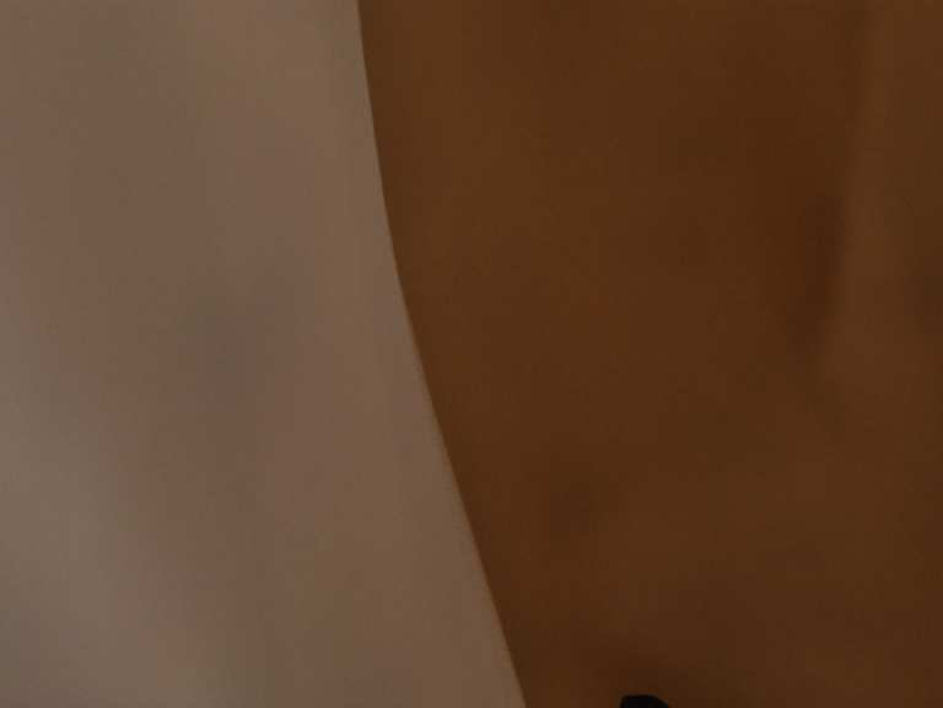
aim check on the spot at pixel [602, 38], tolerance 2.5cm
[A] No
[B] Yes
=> A
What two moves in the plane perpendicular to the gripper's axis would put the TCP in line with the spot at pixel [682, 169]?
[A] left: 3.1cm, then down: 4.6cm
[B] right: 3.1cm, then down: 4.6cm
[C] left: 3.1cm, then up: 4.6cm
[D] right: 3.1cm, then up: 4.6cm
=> D
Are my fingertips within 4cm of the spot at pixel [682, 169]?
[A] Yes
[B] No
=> B
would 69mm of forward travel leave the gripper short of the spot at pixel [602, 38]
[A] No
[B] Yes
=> A
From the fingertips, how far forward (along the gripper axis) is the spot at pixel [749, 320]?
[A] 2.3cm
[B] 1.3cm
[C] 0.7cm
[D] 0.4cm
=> A
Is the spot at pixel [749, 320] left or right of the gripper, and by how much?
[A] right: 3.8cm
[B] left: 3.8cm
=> A
